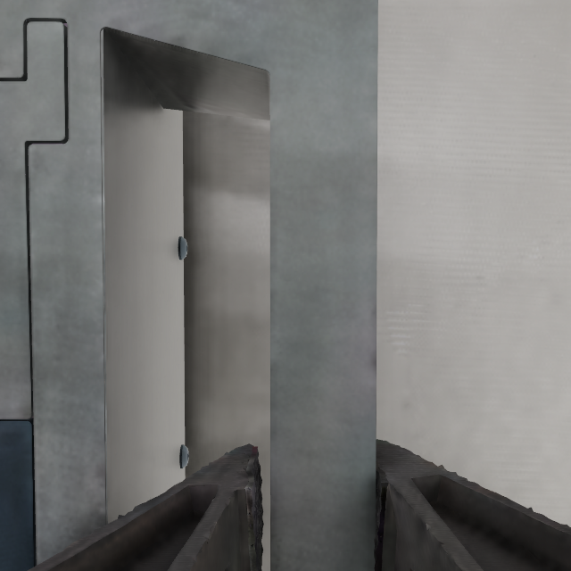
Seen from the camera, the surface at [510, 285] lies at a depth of 17.9 cm.
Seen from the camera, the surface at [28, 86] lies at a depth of 9.0 cm.
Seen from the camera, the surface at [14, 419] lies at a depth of 9.3 cm.
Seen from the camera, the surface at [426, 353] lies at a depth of 17.9 cm.
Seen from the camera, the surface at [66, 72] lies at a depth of 9.1 cm.
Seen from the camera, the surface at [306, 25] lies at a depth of 9.0 cm.
